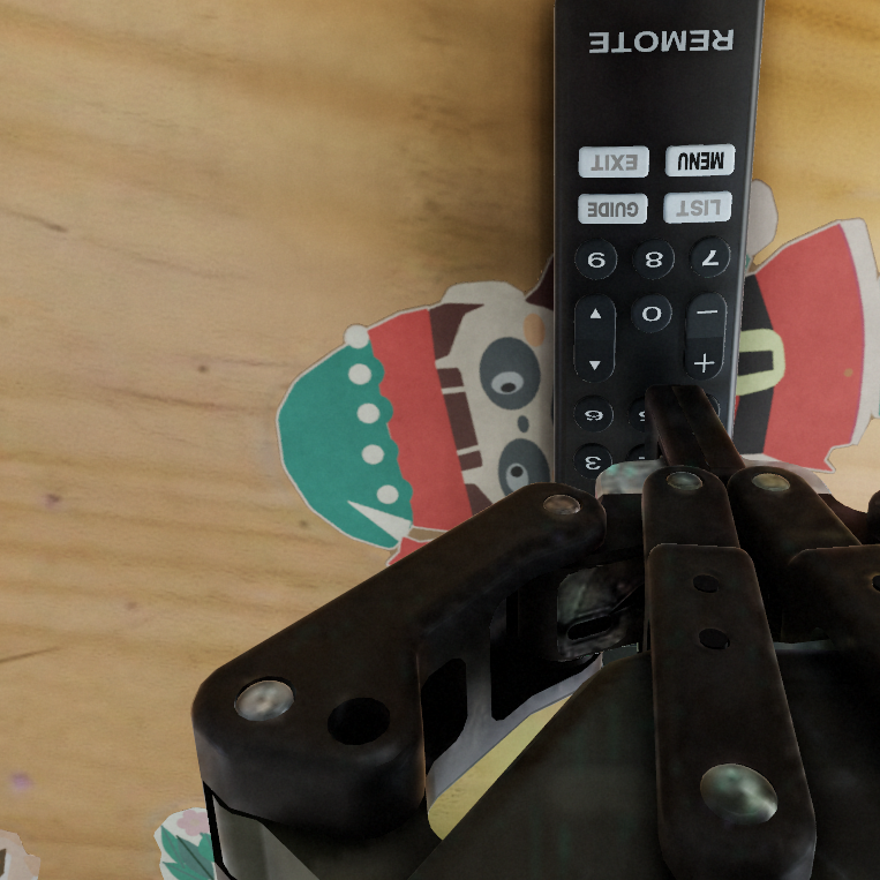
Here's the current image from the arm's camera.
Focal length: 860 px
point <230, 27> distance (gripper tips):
11.6 cm
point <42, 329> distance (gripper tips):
13.3 cm
